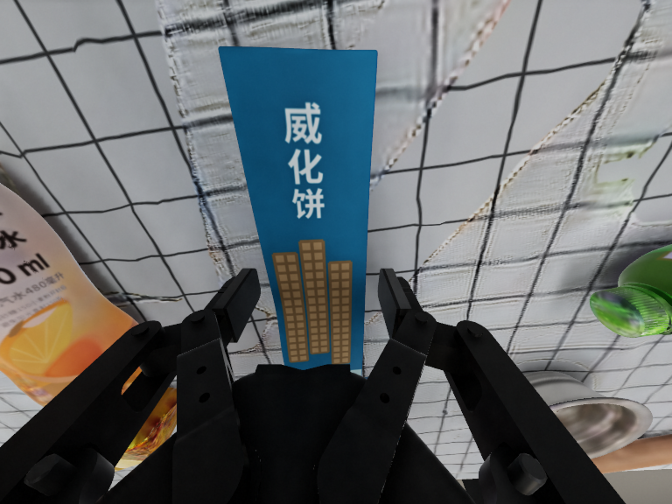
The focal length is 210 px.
Estimate depth: the blue cookie box @ (x=311, y=233).
Answer: 9.5 cm
Check whether the distance from the camera to the green drink bottle @ (x=641, y=272) is below 30 cm. Write 1 for yes and 0 for no.
Answer: 1
how far between pixel (x=14, y=227) and the green drink bottle @ (x=641, y=272)
Answer: 39.0 cm
What depth does the camera see pixel (x=229, y=302) at?
Answer: 9.6 cm
Compare the depth of pixel (x=14, y=227) and pixel (x=402, y=304). Which is farther?
Answer: Pixel (x=14, y=227)
Tell me the distance between the blue cookie box @ (x=311, y=233) and pixel (x=229, y=302).
Answer: 4.9 cm
From this vantage point, how far off is pixel (x=227, y=54)?
Answer: 6.6 cm
